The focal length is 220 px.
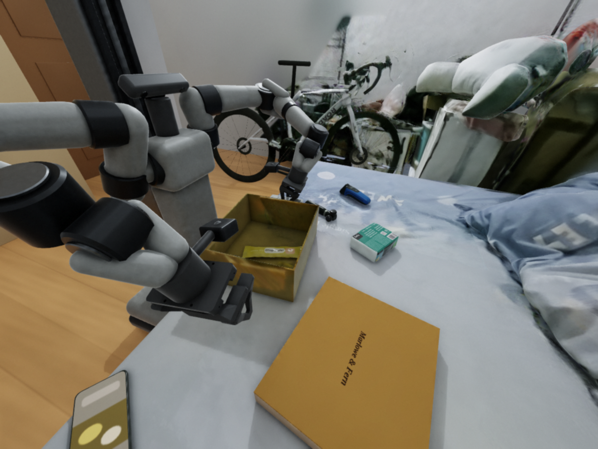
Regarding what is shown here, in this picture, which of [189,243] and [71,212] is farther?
[189,243]

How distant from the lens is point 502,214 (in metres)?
0.73

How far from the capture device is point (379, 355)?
1.351 ft

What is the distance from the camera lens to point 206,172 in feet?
2.33

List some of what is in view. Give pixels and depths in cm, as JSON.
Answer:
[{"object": "brown box lid", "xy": [345, 367], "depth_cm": 39.3}, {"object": "yellow snack packet", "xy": [284, 252], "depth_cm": 65.4}, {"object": "green white package", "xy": [374, 241], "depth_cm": 67.2}, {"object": "blue electric shaver", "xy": [365, 199], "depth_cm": 91.0}]

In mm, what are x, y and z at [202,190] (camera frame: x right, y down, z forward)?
(-325, -116, 748)

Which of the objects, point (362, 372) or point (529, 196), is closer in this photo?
point (362, 372)

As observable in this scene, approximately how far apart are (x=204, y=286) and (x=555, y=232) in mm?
917

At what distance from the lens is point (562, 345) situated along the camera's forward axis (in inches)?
18.40

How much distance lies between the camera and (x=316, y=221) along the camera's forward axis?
2.333 feet

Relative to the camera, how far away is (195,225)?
0.76m

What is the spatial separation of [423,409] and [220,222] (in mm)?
429

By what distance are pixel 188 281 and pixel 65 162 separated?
210.2 centimetres

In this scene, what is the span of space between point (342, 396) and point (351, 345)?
85mm

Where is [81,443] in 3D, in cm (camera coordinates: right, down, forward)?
(-32.2, 32.3, 32.8)

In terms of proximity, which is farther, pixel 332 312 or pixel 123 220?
pixel 332 312

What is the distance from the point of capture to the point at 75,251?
7.78 inches

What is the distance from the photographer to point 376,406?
0.35 m
